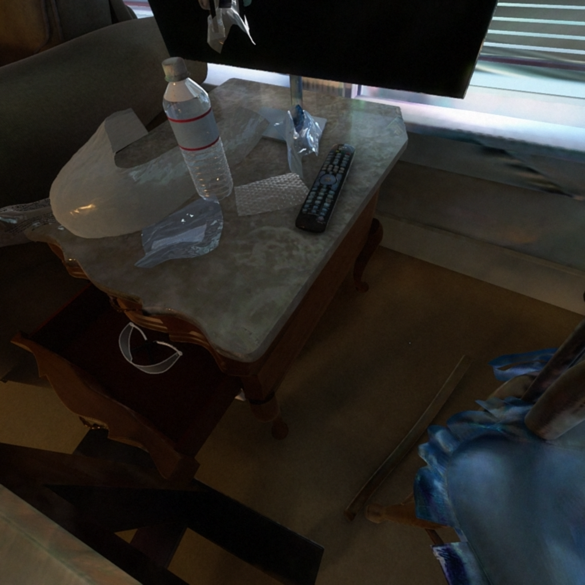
- Which is the far one, the curved translucent plastic sheet at <95, 199> or point <368, 442>? Answer in JSON.
- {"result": "point <368, 442>"}
- What's the distance from my viewpoint to the clear wrapper at <193, 223> in millimeters? Answer in JSON.
- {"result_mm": 476}
- From the camera's point of view, is the clear plastic packaging at <246, 202> more than 930 millimetres away? Answer in JSON.
- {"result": false}
- How far off is the eyewear at <124, 339> from whoever took this picture in millimeters? Answer in JSON.
- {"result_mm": 612}
- Along the viewing direction, how far away is the clear plastic bag at <307, 134> in millimeters? Answer in JSON.
- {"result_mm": 503}
- If I'm looking through this camera, how far away is the clear plastic water bottle at <201, 167> in millimeters? Answer in JSON.
- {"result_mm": 456}
- Could you estimate how far point <100, 4> is from the camera in millimeters? Answer in JSON.
- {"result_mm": 658}
- Please estimate how far the eyewear at <124, 339> lies from the clear wrapper at <193, 223>. [millimeters] Answer in JSON.
- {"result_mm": 311}
